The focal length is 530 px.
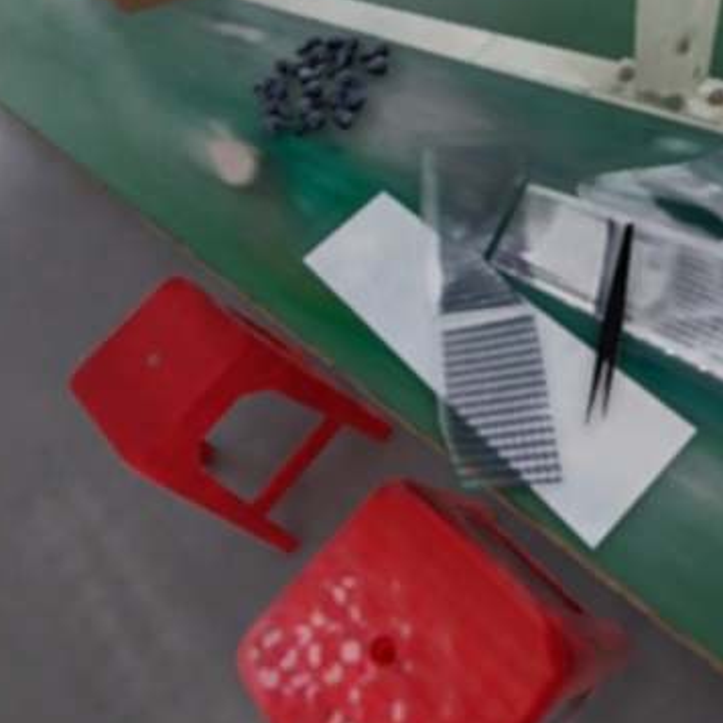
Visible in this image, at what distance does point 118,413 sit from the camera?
91.8 cm

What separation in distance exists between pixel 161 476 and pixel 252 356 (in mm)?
234

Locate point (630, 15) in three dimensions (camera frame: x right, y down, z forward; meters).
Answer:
(0.246, -0.311, 0.439)

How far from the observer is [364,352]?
387 millimetres

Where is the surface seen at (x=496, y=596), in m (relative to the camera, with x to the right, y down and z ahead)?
(0.142, 0.231, 0.513)

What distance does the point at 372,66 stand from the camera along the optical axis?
0.52 meters

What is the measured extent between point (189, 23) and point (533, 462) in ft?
2.44

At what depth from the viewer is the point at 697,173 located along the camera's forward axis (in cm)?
33.3

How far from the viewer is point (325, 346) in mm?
404

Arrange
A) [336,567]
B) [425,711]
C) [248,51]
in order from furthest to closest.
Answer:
1. [248,51]
2. [336,567]
3. [425,711]

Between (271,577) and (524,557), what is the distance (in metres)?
0.63

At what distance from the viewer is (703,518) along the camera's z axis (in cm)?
25.2

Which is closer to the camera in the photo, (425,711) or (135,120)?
(425,711)

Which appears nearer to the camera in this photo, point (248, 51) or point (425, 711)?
point (425, 711)

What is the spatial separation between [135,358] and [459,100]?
2.338ft

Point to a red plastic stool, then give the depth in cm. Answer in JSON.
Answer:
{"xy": [409, 592], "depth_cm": 55.2}

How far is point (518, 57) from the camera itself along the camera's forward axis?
45.7 centimetres

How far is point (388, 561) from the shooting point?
575 millimetres
